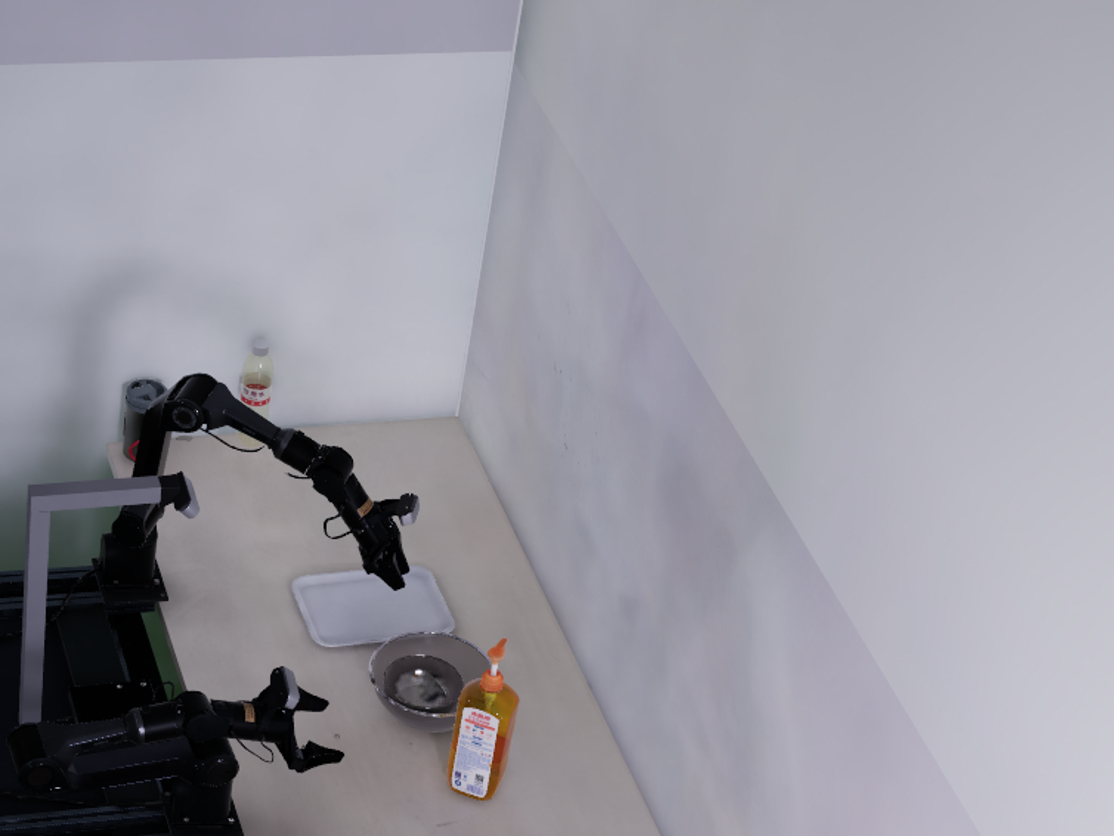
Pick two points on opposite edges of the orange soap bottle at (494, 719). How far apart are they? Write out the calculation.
Actual span: about 9.8 cm
Opposite edges: (456, 712), (515, 723)
Span in the image = sqrt((515 - 456)^2 + (723 - 712)^2) = 60 px
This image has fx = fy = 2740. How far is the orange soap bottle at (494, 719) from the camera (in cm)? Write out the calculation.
Depth = focal length * actual span / span in the image = 2740 * 9.8 / 60 = 447.5 cm
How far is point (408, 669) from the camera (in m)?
4.676
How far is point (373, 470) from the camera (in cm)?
517.9
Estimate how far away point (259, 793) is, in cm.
444.7
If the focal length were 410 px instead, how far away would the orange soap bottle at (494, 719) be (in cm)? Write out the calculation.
Depth = focal length * actual span / span in the image = 410 * 9.8 / 60 = 67.0 cm
